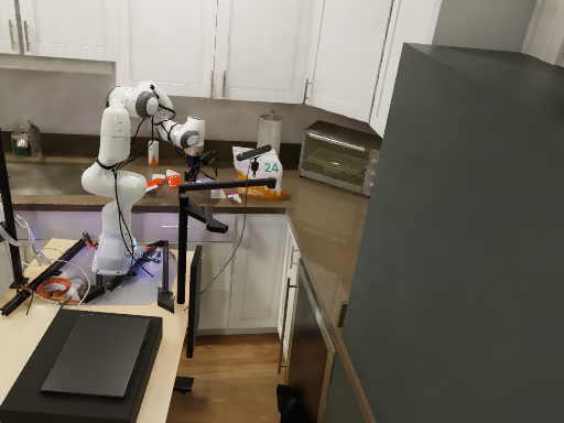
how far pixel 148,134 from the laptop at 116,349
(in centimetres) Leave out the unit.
164

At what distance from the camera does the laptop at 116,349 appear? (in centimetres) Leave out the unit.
164

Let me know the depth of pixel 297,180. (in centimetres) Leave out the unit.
299

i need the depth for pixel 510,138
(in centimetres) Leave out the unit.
94

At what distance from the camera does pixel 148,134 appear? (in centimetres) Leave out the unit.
301

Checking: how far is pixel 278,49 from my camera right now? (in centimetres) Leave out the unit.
261

